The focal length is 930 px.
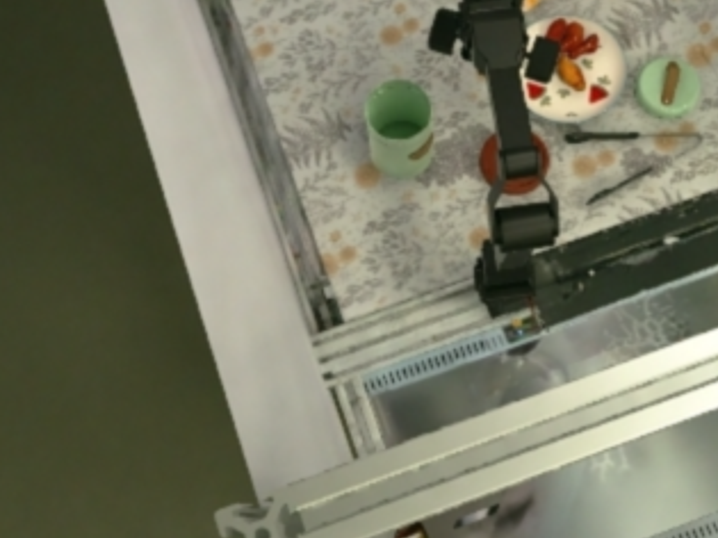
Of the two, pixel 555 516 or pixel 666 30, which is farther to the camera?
pixel 666 30

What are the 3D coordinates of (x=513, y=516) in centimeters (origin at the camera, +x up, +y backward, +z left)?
(-37.9, -141.6, -23.8)

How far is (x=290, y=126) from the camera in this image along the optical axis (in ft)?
5.337

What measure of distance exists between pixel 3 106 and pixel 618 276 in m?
1.770

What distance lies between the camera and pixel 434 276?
1.533 m

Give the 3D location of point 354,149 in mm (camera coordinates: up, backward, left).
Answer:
(205, -1606, 7)

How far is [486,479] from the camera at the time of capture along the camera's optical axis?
47.5 centimetres

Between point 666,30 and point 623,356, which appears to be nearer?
point 623,356

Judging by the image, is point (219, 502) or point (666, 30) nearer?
point (666, 30)

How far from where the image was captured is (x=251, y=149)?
167.0cm

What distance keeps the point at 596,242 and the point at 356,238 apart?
0.397m

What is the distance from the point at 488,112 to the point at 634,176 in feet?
0.890

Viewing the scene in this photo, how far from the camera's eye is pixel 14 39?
8.505ft

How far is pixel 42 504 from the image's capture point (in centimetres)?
224.5

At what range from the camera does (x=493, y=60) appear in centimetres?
114.1

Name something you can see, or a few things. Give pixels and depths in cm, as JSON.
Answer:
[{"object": "green lid", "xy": [668, 101], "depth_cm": 155.5}, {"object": "tall green food container", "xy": [390, 124], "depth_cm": 160.3}]

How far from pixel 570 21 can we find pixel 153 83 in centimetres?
107.5

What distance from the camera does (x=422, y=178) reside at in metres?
1.581
